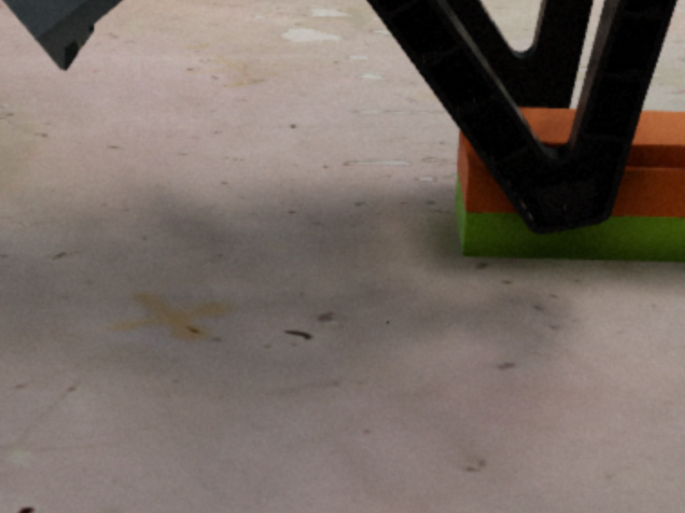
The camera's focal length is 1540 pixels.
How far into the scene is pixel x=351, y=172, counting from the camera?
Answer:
Roughly 37.4 cm.
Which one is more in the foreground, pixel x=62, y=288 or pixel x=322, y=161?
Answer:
Pixel x=62, y=288.
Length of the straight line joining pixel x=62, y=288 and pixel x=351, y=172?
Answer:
Roughly 9.5 cm.
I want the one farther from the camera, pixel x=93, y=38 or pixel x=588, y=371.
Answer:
Pixel x=93, y=38.
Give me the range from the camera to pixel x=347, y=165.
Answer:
Roughly 37.9 cm.
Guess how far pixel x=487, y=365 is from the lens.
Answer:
Roughly 27.4 cm.
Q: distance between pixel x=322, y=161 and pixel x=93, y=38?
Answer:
Roughly 14.3 cm.
